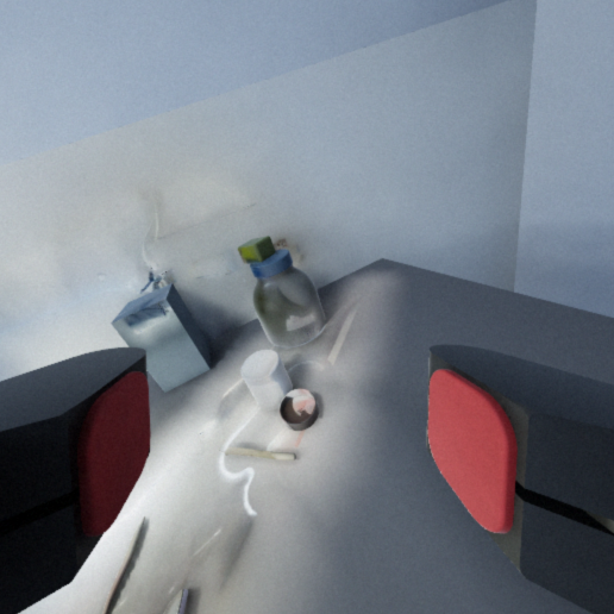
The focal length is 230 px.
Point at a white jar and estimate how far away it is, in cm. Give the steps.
Location: (265, 377)
Endpoints: (254, 353), (279, 403)
Apparent size = √((279 − 254)² + (403 − 353)²) = 56 px
True size ≈ 8.9 cm
Distance from the camera = focal length × true size ÷ apparent size = 230 × 8.9 ÷ 56 = 36.6 cm
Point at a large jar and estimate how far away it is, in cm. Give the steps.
Location: (280, 289)
Endpoints: (266, 259), (305, 342)
Apparent size = √((305 − 266)² + (342 − 259)²) = 92 px
True size ≈ 19.3 cm
Distance from the camera = focal length × true size ÷ apparent size = 230 × 19.3 ÷ 92 = 48.2 cm
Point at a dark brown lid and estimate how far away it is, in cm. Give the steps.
Location: (299, 414)
Endpoints: (298, 389), (298, 430)
Apparent size = 430 − 389 = 41 px
True size ≈ 6.2 cm
Distance from the camera = focal length × true size ÷ apparent size = 230 × 6.2 ÷ 41 = 34.8 cm
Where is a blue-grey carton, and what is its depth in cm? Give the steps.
Location: (179, 333)
Endpoints: (138, 297), (188, 380)
Apparent size = √((188 − 138)² + (380 − 297)²) = 97 px
True size ≈ 21.9 cm
Distance from the camera = focal length × true size ÷ apparent size = 230 × 21.9 ÷ 97 = 51.9 cm
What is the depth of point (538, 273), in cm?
86.5
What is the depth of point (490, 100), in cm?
66.3
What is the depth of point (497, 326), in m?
0.361
